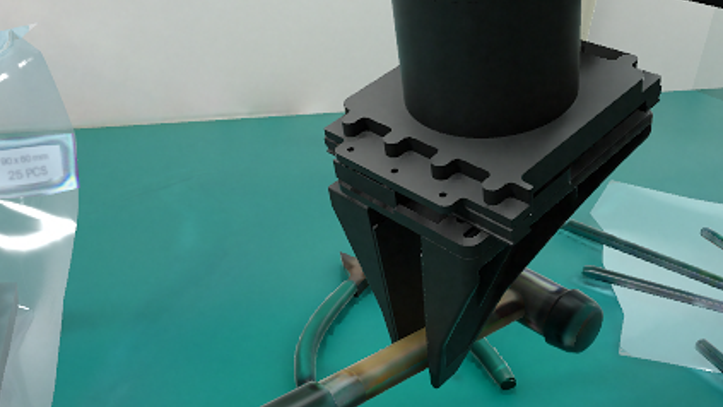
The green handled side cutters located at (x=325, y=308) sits 46.6 cm from the camera.
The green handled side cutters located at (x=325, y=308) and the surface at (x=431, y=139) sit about 23.1 cm from each other.
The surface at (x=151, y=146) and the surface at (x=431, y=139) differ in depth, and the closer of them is the surface at (x=431, y=139).
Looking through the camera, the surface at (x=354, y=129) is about 26.9 cm away.
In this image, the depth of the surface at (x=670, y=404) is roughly 44.4 cm.
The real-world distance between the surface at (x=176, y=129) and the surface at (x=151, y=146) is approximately 5.4 cm.
